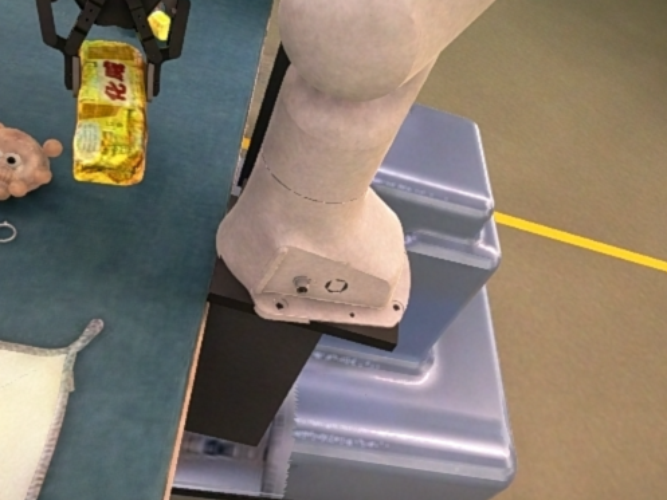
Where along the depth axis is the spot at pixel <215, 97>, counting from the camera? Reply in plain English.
Depth: 846 millimeters.
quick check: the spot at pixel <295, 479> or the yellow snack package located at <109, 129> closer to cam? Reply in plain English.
The yellow snack package located at <109, 129> is nearer the lens.
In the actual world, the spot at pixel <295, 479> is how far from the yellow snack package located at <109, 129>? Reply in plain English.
Around 680 millimeters.
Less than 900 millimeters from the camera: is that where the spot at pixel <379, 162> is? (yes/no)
Yes.
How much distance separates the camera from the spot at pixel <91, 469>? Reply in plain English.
Its depth is about 519 millimeters.
